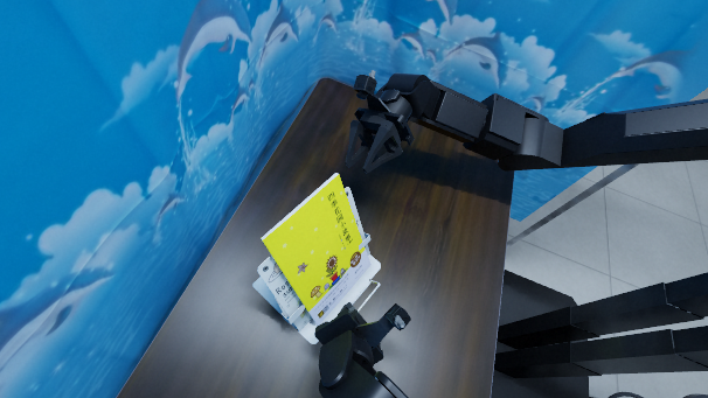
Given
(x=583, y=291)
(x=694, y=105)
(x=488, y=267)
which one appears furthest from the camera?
(x=583, y=291)

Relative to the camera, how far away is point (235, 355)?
55.2cm

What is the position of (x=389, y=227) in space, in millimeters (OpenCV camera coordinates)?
(79, 63, 728)

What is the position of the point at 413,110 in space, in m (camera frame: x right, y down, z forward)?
(0.105, -0.159, 0.584)

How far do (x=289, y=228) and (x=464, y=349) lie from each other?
42.0cm

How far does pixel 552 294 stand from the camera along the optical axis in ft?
4.129

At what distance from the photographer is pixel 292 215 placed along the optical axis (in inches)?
18.74

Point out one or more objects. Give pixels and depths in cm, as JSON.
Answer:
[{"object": "yellow book", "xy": [312, 262], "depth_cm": 53.5}, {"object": "book stand", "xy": [268, 281], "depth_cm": 49.1}]

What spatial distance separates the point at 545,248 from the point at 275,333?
1.558m

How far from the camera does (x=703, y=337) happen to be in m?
0.546

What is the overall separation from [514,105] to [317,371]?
2.084 ft

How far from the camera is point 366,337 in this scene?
0.494 m

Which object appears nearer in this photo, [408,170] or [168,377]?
[168,377]

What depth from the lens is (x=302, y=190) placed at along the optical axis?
0.736 m

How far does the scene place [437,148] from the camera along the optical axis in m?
0.871

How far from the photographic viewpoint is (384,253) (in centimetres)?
69.4

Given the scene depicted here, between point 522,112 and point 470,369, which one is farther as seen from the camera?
point 522,112

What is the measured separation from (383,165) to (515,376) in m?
0.841
